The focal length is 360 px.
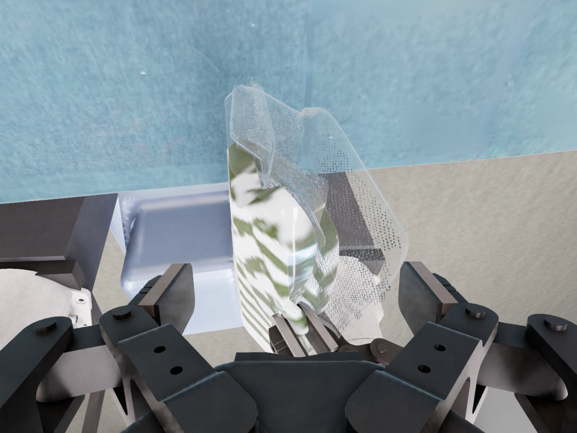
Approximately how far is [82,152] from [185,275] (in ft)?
1.169

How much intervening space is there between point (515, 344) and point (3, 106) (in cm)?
46.7

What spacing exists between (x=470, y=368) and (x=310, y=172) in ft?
0.366

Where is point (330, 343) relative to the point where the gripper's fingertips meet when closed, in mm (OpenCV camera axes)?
(21, 45, 47)

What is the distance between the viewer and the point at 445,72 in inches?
16.15

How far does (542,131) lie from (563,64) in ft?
0.322

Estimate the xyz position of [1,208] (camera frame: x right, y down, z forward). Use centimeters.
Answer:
(-47.1, -1.4, 58.6)

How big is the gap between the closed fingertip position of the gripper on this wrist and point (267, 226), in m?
0.038

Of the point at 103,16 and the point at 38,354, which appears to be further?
the point at 103,16

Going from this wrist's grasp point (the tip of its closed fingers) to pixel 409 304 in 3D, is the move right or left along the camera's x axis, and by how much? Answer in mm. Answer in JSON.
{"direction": "right", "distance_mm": 43}

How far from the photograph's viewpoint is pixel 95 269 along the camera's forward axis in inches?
26.49

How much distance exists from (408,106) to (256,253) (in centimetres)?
32.2

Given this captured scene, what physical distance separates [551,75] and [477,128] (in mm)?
96

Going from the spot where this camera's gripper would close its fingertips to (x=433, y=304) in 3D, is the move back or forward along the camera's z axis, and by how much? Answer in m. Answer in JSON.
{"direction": "back", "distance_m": 0.042}

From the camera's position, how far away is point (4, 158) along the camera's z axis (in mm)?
407

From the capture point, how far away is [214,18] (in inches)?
13.22

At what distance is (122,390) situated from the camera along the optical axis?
0.330 ft

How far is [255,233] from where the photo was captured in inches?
7.62

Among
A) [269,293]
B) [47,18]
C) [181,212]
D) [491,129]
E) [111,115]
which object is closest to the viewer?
[269,293]

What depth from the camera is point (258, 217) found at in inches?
7.25

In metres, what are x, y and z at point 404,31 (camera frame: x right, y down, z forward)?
(0.120, -0.192, 0.370)

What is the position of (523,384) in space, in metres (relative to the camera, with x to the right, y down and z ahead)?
(0.063, 0.045, 0.096)

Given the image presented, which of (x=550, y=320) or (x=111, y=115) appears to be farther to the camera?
(x=111, y=115)

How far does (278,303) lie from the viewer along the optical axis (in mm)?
210

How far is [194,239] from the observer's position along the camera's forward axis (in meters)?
0.621

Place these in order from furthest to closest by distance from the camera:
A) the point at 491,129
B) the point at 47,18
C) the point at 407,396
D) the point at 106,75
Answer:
the point at 491,129, the point at 106,75, the point at 47,18, the point at 407,396

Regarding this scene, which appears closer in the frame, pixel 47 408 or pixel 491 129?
pixel 47 408
